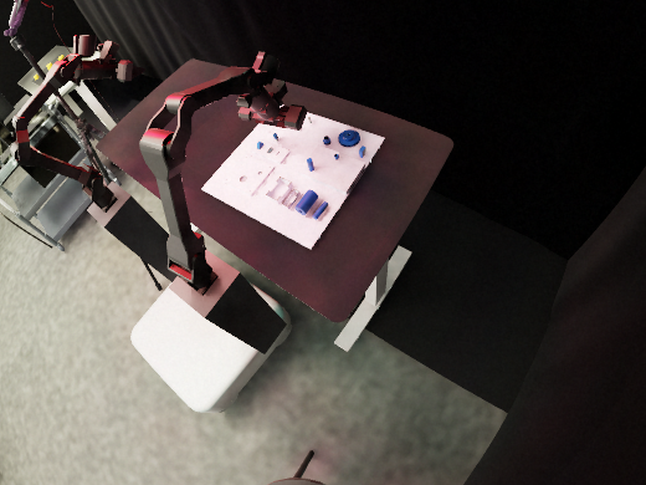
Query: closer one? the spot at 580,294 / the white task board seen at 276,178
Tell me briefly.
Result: The white task board seen at 276,178, I think.
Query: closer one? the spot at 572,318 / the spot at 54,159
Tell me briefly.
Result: The spot at 54,159, I think.
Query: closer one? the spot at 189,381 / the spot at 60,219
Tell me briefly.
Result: The spot at 189,381, I think.
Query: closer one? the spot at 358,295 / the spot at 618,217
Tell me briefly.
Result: The spot at 358,295, I think.
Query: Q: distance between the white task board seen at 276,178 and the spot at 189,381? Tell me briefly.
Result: roughly 85.9 cm
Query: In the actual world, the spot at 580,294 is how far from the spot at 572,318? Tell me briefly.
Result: Estimated: 9.7 cm.
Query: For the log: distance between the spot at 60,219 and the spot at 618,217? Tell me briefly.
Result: It comes to 293.8 cm.
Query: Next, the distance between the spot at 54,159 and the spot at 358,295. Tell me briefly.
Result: My estimate is 88.5 cm.
